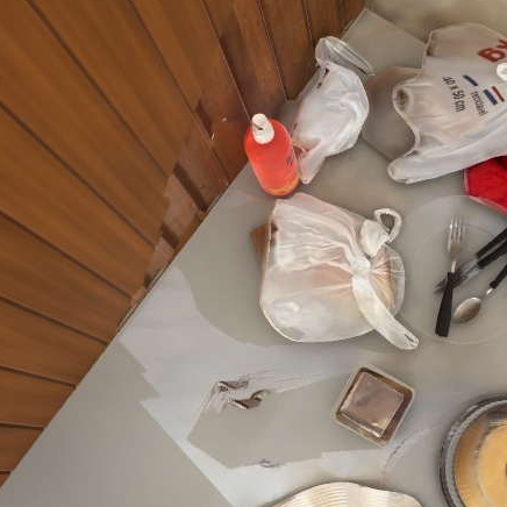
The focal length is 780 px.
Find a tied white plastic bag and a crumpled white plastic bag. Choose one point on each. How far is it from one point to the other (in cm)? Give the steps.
Tied white plastic bag: pixel (492, 116), depth ≈ 110.4 cm
Crumpled white plastic bag: pixel (329, 112), depth ≈ 113.5 cm
Offset in the image plane ≈ 23.0 cm
Depth offset = 113.5 − 110.4 = 3.1 cm
Total distance = √(offset in the image plane² + depth offset²) = √(23.0² + 3.1²) = 23.2 cm
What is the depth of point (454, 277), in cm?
116.4
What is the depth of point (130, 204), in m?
1.008
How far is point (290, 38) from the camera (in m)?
1.127
